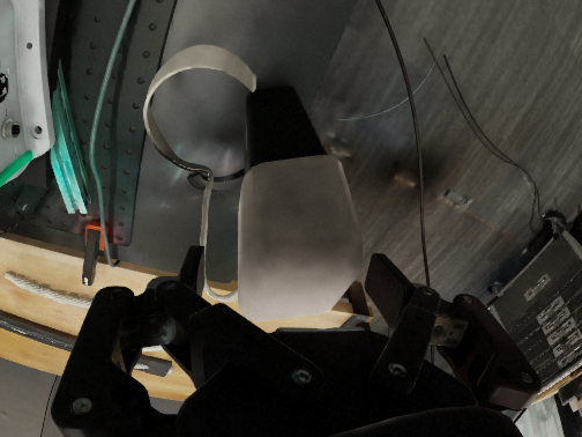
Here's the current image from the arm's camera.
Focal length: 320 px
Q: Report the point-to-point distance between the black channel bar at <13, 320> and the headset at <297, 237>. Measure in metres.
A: 0.689 meters
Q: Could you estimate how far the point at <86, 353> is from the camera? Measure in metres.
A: 0.064 meters
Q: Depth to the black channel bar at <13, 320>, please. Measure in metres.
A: 0.451 meters
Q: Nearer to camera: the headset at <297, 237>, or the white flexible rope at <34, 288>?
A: the headset
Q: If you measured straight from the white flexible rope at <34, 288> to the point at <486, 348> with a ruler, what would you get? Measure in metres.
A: 0.591 meters
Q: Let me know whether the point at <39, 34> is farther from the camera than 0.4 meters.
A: no
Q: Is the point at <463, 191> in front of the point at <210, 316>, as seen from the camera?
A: no
